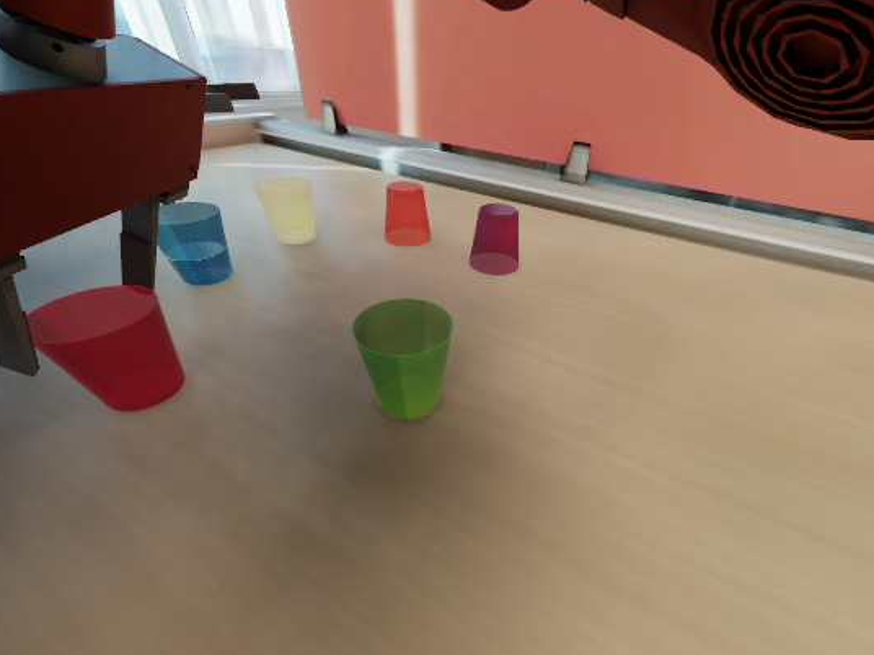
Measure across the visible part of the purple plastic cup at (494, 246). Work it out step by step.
Actual size ≈ 9.9 cm
Edges: (494, 203), (494, 274)
Apparent size = 274 - 203 = 71 px
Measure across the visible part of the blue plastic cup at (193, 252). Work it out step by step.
Actual size ≈ 10.6 cm
Edges: (183, 202), (201, 286)
Apparent size = sqrt((201 - 183)^2 + (286 - 202)^2) = 86 px
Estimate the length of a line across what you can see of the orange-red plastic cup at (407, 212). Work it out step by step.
Actual size ≈ 9.9 cm
Edges: (407, 180), (407, 245)
Apparent size = 245 - 180 = 65 px
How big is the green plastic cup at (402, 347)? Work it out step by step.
Actual size ≈ 10.2 cm
Edges: (402, 298), (402, 418)
Apparent size = 418 - 298 = 120 px
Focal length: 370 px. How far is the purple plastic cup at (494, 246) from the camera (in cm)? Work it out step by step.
Depth = focal length * actual size / apparent size = 370 * 9.9 / 71 = 51.6 cm
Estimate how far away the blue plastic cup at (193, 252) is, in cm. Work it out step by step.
Depth = focal length * actual size / apparent size = 370 * 10.6 / 86 = 45.6 cm
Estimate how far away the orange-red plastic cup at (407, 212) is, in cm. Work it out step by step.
Depth = focal length * actual size / apparent size = 370 * 9.9 / 65 = 56.4 cm
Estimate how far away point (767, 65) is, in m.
0.090
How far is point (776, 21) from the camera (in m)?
0.077
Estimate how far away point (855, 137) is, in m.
0.094
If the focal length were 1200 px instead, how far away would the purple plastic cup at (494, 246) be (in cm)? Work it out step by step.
Depth = focal length * actual size / apparent size = 1200 * 9.9 / 71 = 167.3 cm
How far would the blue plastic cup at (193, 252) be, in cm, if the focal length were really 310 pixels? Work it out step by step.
Depth = focal length * actual size / apparent size = 310 * 10.6 / 86 = 38.2 cm
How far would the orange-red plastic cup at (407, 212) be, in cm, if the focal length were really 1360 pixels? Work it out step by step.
Depth = focal length * actual size / apparent size = 1360 * 9.9 / 65 = 207.1 cm
